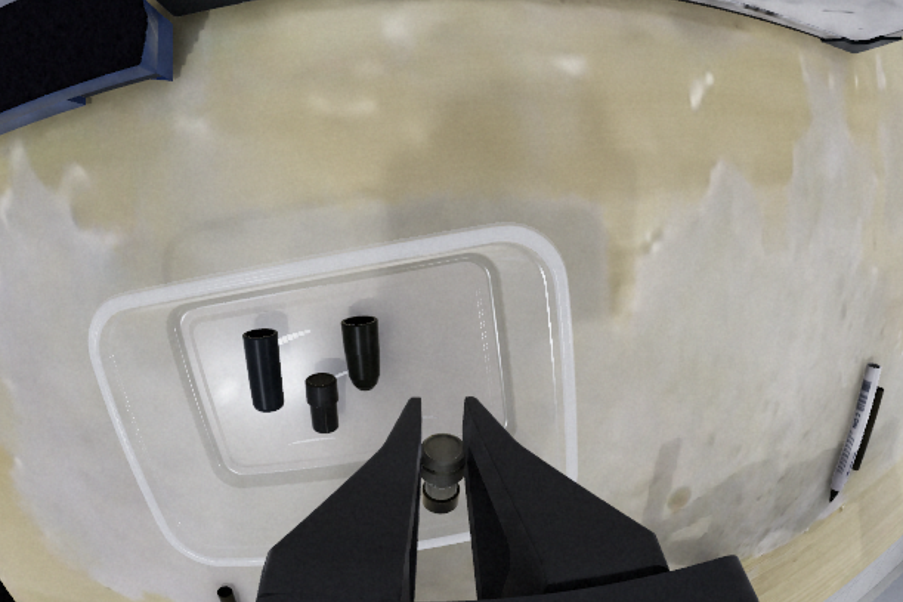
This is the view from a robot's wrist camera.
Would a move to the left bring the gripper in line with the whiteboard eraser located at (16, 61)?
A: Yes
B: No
A
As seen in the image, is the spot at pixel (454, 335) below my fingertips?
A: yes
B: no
B
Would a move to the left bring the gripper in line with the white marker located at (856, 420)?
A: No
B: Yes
A
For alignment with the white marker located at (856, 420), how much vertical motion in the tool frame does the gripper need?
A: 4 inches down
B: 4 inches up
A
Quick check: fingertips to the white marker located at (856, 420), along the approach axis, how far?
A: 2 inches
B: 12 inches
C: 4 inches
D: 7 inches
A
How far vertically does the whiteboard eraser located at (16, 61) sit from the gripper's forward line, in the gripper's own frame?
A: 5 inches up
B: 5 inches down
A
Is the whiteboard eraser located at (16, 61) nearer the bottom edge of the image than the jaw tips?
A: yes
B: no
B
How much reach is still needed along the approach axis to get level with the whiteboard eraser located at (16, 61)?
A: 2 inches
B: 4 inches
A
